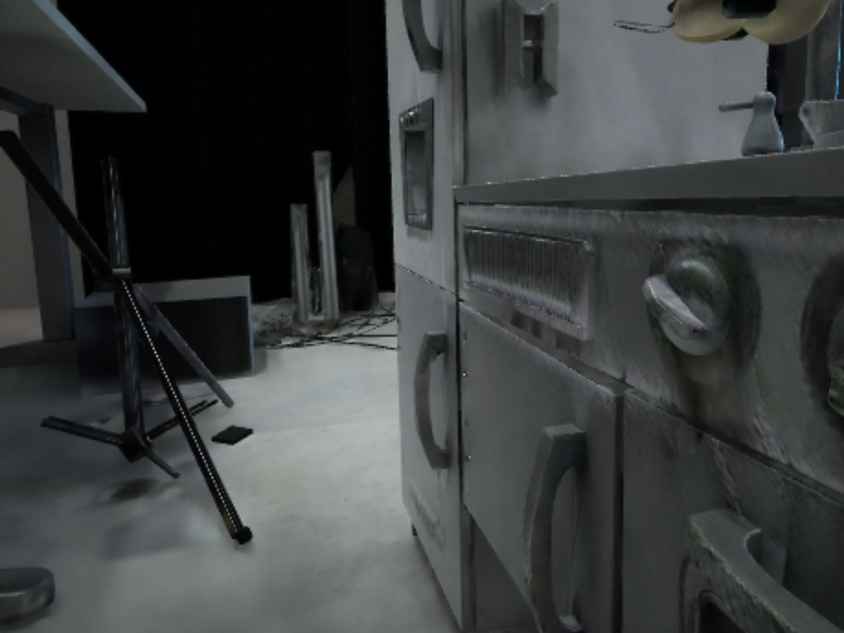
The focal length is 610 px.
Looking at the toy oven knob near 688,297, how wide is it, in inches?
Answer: About 1.0 inches.
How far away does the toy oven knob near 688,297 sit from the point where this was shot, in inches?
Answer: Maybe 8.1 inches.
